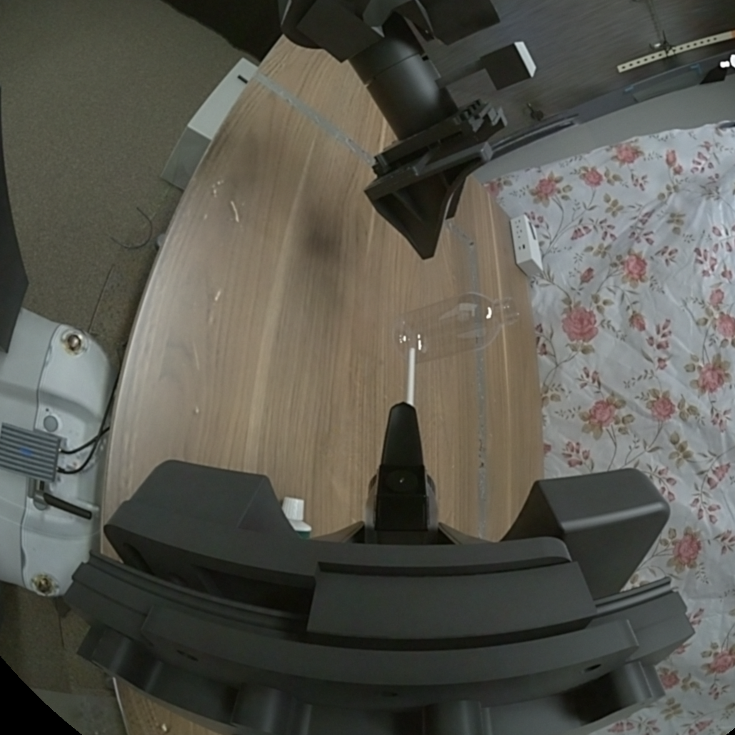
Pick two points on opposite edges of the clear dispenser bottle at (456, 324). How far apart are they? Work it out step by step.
Real size ≈ 13.9 cm
Endpoints: (392, 341), (517, 309)
Apparent size = √((517 − 392)² + (341 − 309)²) = 129 px
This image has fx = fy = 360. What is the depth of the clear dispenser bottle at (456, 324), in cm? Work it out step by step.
Distance from the camera = focal length × real size ÷ apparent size = 360 × 13.9 ÷ 129 = 38.8 cm
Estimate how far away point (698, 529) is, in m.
0.427
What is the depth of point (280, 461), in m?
0.266
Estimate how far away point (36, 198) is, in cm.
63.6
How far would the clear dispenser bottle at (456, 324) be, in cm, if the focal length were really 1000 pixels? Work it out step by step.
Distance from the camera = focal length × real size ÷ apparent size = 1000 × 13.9 ÷ 129 = 107.8 cm
